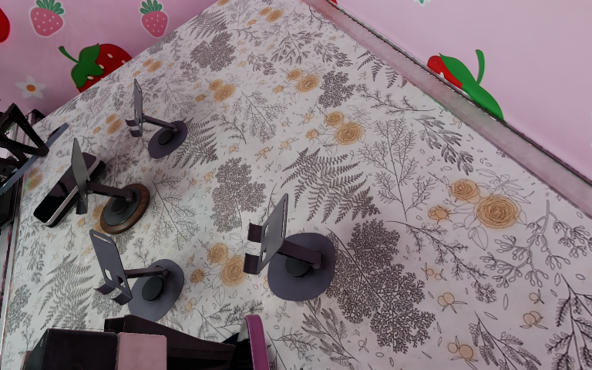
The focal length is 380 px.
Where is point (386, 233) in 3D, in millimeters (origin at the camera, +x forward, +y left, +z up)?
(424, -100, -53)

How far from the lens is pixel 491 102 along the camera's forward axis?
0.471 m

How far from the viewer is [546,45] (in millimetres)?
344

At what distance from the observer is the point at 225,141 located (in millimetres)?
628

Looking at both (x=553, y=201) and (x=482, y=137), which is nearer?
(x=553, y=201)

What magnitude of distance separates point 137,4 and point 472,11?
0.840 meters

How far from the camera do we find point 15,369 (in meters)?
0.526

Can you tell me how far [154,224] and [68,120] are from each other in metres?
0.504

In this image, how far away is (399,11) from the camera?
0.553 metres

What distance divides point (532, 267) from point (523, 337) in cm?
6.4

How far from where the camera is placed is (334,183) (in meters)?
0.491

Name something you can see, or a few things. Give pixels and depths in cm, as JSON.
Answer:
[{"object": "pink phone", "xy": [244, 349], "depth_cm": 20.4}, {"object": "grey phone stand", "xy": [153, 290], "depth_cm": 49.8}]

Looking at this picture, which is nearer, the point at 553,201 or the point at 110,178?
the point at 553,201

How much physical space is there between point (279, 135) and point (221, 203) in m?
0.135

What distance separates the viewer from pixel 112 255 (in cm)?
43.2

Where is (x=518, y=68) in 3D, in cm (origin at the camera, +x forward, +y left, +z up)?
(39.5, -22.9, 11.9)

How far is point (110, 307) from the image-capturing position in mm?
522

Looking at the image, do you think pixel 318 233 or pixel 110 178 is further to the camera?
pixel 110 178
